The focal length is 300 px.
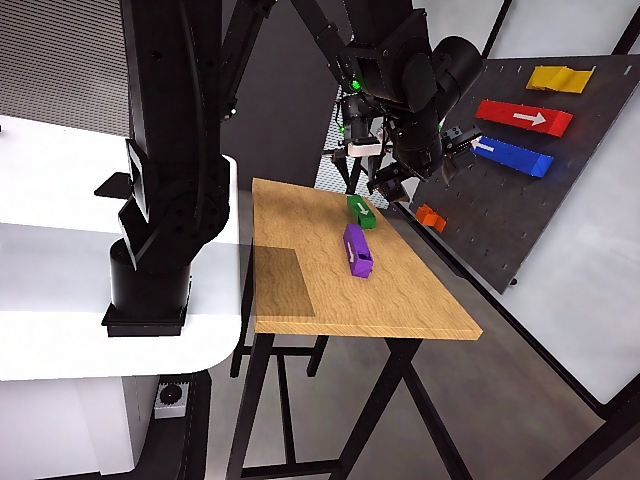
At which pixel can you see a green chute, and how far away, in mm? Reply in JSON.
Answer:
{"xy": [354, 204], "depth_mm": 741}

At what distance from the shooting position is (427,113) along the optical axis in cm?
33.6

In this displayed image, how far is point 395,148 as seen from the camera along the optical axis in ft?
1.208

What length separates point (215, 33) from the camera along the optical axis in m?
0.184

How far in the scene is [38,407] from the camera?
521 mm

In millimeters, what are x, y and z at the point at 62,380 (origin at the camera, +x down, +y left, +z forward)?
(233, 427, 505)

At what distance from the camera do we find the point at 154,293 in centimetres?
24.4

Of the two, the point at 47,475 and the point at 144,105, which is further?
the point at 47,475

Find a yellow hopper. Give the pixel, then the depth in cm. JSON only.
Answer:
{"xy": [540, 75], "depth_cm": 50.5}

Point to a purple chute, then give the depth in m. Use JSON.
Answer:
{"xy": [359, 264], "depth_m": 0.495}

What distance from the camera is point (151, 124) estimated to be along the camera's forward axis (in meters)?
0.190

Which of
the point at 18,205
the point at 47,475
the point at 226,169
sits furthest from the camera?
the point at 47,475

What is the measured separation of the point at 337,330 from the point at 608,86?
1.687ft

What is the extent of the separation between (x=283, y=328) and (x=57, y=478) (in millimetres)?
670

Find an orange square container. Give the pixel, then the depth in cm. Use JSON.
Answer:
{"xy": [424, 217], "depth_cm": 75.2}

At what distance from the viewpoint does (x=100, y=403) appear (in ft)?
1.648

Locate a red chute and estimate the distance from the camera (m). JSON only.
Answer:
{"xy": [546, 117], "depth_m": 0.485}

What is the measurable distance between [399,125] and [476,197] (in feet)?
1.250

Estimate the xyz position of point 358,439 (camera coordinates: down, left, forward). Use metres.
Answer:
(0.458, -0.088, 0.699)

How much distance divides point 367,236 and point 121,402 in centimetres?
54.4

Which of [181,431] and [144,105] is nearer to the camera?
[144,105]

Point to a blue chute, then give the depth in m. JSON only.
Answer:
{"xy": [510, 154], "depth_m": 0.542}

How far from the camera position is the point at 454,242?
2.269ft
